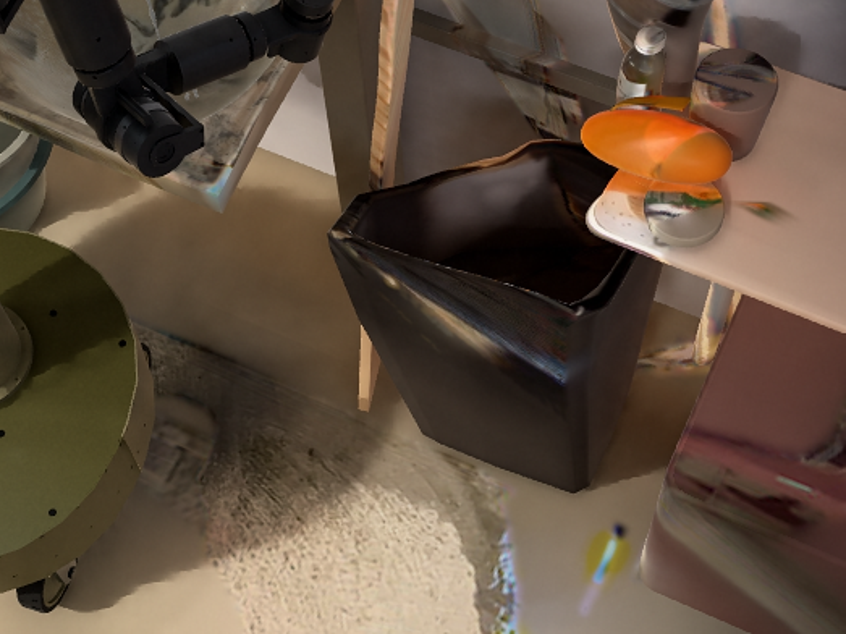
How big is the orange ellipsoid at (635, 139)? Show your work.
Physical span: about 19.8 cm
Endpoints: (582, 126), (731, 164)
Apparent span = sqrt((731 - 582)^2 + (164 - 126)^2) = 154 px
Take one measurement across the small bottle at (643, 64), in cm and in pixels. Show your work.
Physical span: about 5.2 cm
Endpoints: (623, 62), (664, 68)
Apparent span = sqrt((664 - 623)^2 + (68 - 62)^2) = 41 px
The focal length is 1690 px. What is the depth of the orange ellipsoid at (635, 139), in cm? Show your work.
Distance = focal length * physical span / apparent span = 1690 * 19.8 / 154 = 217.3 cm
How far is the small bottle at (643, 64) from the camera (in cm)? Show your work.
Distance = focal length * physical span / apparent span = 1690 * 5.2 / 41 = 214.3 cm
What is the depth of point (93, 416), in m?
2.663
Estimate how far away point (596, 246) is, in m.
2.566
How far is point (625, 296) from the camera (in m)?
2.367
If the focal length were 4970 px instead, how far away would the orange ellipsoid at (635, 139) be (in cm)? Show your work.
Distance = focal length * physical span / apparent span = 4970 * 19.8 / 154 = 639.0 cm
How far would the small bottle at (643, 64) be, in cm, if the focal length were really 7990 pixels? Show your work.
Distance = focal length * physical span / apparent span = 7990 * 5.2 / 41 = 1013.4 cm
